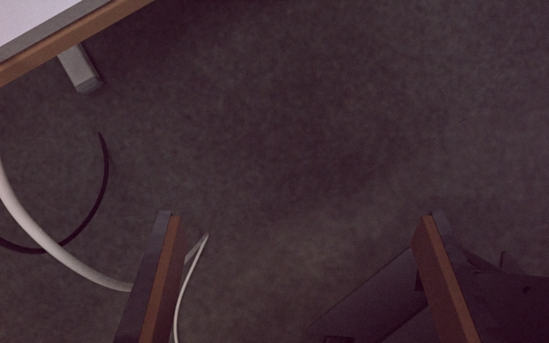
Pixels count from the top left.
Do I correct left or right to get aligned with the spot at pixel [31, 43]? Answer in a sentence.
Aligning the TCP with the spot at pixel [31, 43] requires a shift to the left.

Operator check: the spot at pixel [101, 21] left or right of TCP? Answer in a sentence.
To reach the spot at pixel [101, 21], the hand has to go left.

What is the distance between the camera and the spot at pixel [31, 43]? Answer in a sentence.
The spot at pixel [31, 43] lies at roughly 203 mm from the camera.

